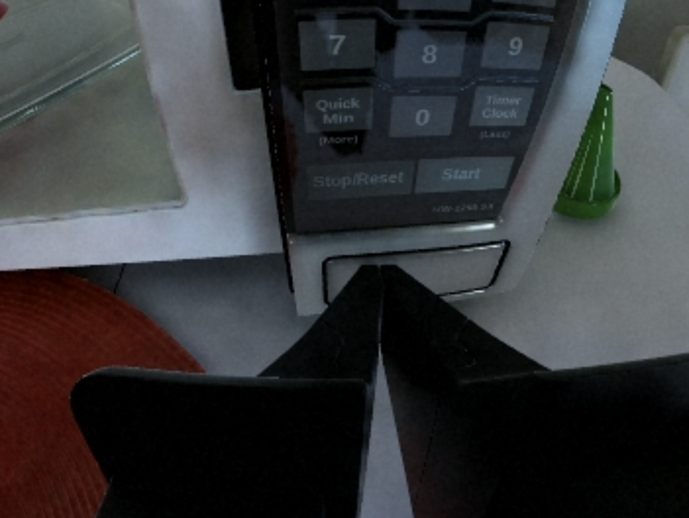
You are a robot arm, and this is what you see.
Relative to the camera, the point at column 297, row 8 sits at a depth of 3.2 in.
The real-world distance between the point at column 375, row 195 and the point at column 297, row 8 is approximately 2.3 in.
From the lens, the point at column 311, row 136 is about 4.2 in away.
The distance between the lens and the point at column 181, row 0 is 4.0 in.
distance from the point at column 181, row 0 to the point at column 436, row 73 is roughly 2.7 in
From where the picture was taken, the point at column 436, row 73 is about 3.8 in away.
